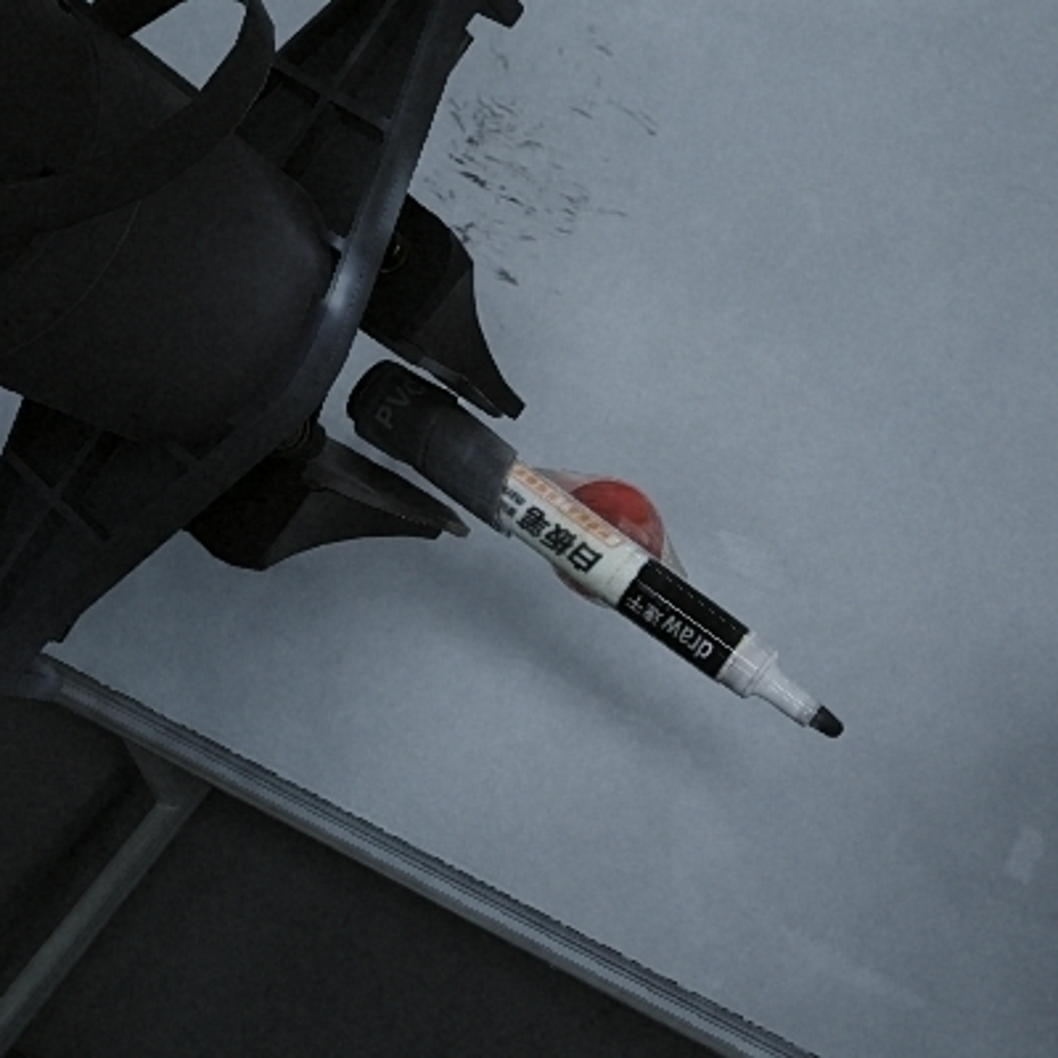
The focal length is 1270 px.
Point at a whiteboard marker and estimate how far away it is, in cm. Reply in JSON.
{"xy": [453, 450], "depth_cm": 29.3}
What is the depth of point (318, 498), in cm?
24.5
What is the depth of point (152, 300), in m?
0.19
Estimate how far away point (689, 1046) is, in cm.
107.3
